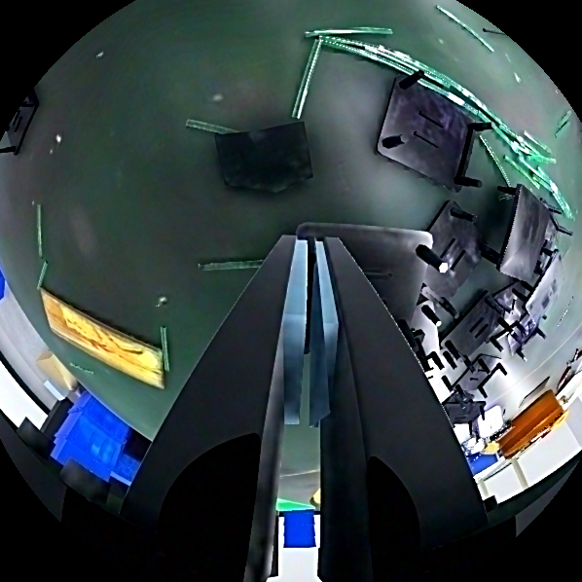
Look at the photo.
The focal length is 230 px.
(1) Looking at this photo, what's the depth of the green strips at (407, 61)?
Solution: ~0.048 meters
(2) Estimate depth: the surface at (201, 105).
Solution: ~0.063 meters
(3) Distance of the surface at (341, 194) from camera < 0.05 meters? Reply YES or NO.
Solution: NO
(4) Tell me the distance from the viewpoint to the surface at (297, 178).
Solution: ~0.071 meters
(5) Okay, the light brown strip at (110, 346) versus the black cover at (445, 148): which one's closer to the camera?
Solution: the black cover
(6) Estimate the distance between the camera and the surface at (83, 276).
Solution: ~0.097 meters
